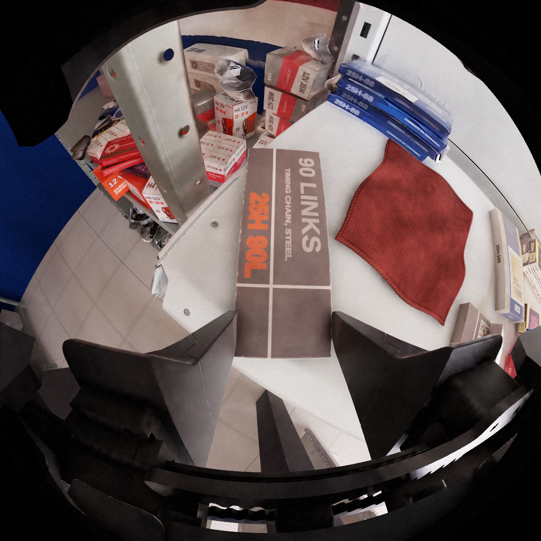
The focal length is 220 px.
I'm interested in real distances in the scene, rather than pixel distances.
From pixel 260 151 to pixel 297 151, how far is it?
2.5 cm

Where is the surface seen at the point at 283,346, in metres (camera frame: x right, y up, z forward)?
(0.006, -0.037, 0.103)

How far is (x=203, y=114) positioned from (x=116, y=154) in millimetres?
214

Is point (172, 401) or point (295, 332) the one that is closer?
point (172, 401)

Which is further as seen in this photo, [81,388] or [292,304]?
[292,304]

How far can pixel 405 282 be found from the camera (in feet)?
0.46

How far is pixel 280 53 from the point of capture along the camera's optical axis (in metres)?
0.20

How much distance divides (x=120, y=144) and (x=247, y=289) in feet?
1.14

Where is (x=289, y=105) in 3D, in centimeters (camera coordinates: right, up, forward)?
(2.8, 24.2, 26.4)

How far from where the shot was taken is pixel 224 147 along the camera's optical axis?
1.033 feet

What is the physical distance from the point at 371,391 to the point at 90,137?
0.51 meters

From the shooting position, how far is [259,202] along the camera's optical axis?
0.405 ft

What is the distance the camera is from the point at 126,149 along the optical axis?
10.03 inches

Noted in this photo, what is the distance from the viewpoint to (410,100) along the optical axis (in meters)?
0.14

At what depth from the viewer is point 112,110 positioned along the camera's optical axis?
41.7 cm

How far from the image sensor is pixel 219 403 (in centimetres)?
7.4

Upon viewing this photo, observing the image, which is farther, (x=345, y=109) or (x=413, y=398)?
(x=345, y=109)

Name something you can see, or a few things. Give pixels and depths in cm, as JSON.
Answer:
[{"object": "blue chain box", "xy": [404, 99], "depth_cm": 14.0}, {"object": "lamp carton", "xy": [294, 68], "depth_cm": 20.3}, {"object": "maroon cloth", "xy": [391, 217], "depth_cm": 15.2}, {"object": "package", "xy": [238, 81], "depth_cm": 24.7}, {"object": "brown box", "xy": [285, 258], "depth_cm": 11.5}]
